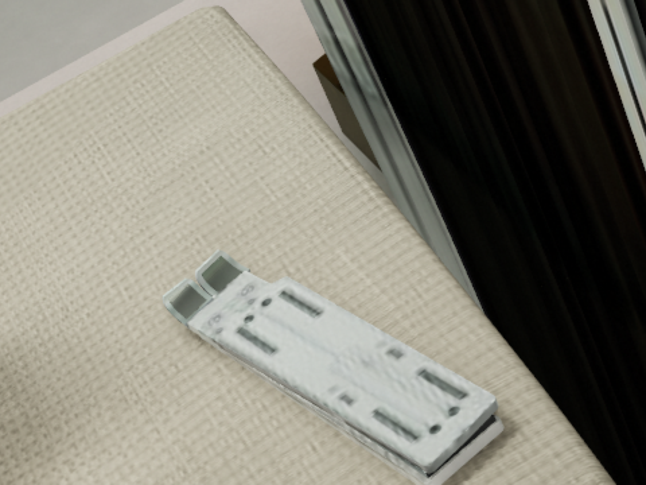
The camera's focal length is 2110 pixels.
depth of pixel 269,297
1.34 metres
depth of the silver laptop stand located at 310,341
1.29 metres
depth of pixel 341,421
1.23 metres
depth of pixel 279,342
1.30 metres
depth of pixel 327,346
1.28 metres
